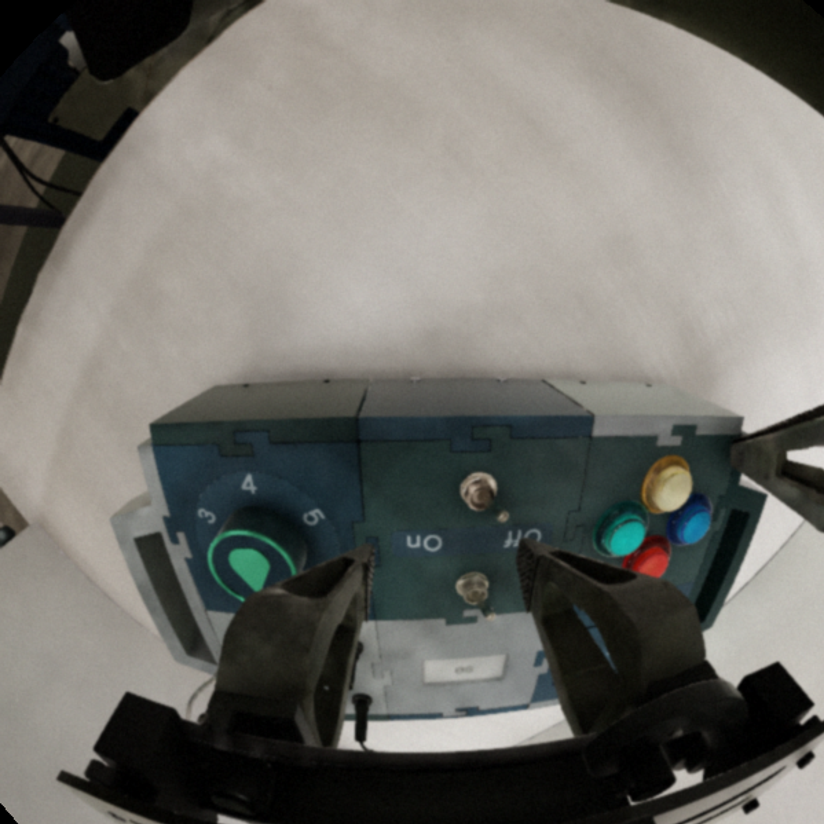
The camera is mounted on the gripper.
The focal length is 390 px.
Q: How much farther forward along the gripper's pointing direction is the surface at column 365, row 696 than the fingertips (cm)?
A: The surface at column 365, row 696 is 2.8 centimetres ahead.
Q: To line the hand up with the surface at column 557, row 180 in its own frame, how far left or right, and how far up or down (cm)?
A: Go 7.7 centimetres right and 17.8 centimetres up.
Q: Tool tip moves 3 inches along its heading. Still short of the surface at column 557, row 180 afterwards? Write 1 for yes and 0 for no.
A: 1
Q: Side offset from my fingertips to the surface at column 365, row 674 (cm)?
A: 4.7 centimetres left.
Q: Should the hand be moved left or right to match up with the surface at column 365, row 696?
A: The answer is left.
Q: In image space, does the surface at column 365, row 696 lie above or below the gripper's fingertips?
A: In the 2D image, the surface at column 365, row 696 is below the gripper's fingertips.
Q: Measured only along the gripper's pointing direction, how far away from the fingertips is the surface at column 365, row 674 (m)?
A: The surface at column 365, row 674: 0.029 metres.
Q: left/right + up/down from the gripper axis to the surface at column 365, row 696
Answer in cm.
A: You'd move 4.9 centimetres left and 13.5 centimetres down.
